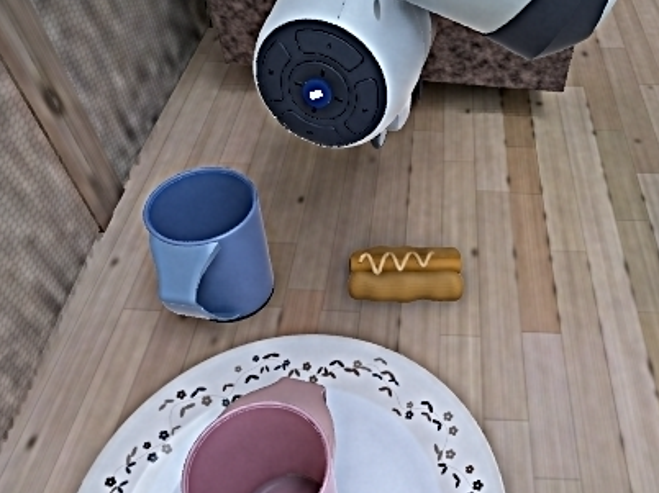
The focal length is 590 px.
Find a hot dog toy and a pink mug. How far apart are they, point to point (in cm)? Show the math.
Hot dog toy: pixel (366, 267), depth ~ 49.2 cm
Pink mug: pixel (241, 457), depth ~ 35.0 cm
Difference in the image plane ~ 12.9 cm
Depth difference = 49.2 - 35.0 = 14.2 cm
Distance = sqrt(difference in the image plane**2 + depth difference**2) = sqrt(12.9**2 + 14.2**2) = 19.2 cm
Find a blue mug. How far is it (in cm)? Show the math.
Position in the image: (213, 282)
Edges: (193, 170), (223, 322)
Span in the image = sqrt((223 - 193)**2 + (322 - 170)**2) = 155 px
Actual span ~ 11.8 cm
Depth = focal length * actual span / span in the image = 590 * 11.8 / 155 = 44.9 cm
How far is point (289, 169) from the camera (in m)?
0.604
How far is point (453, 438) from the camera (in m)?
0.401
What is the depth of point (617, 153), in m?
0.626
